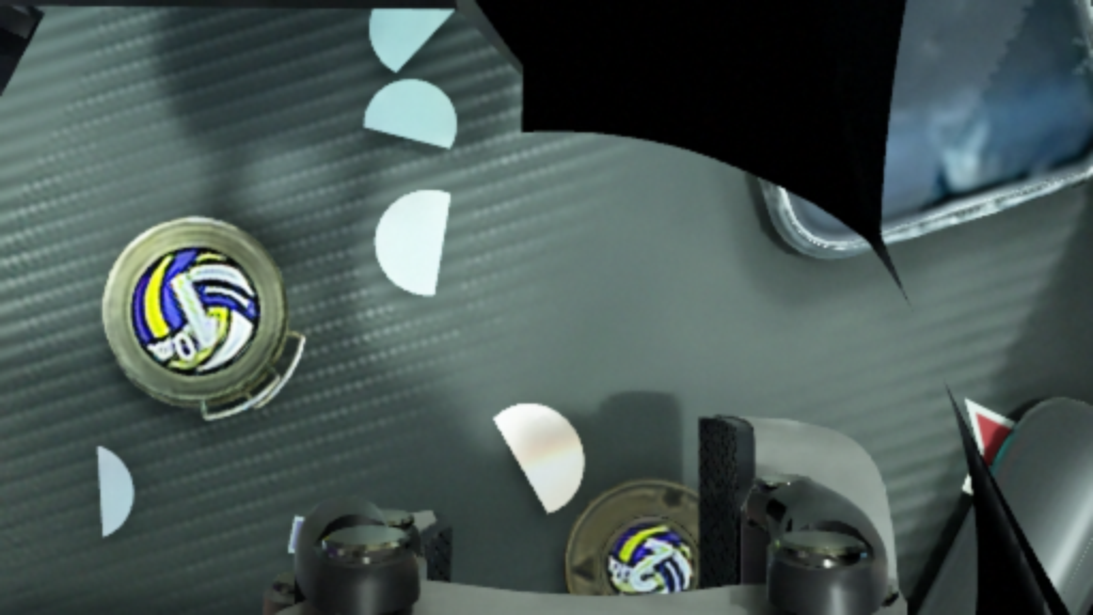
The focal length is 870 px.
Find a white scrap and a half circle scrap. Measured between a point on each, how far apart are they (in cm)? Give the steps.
White scrap: at (549, 430), depth ~ 18.8 cm
Half circle scrap: at (417, 218), depth ~ 18.7 cm
Gap in the image plane ~ 5.4 cm
Depth gap = 18.8 - 18.7 = 0.1 cm
Total distance = sqrt(gap in the image plane**2 + depth gap**2) = sqrt(5.4**2 + 0.1**2) = 5.4 cm
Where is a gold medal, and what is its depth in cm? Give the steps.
Position in the image: (180, 282)
Edge pixels: (102, 319), (288, 319)
Apparent span = 288 - 102 = 186 px
Physical span ~ 4.0 cm
Distance from the camera = focal length * physical span / apparent span = 870 * 4.0 / 186 = 18.7 cm
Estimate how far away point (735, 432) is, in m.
0.131
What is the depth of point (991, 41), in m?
0.179
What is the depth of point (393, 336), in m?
0.190
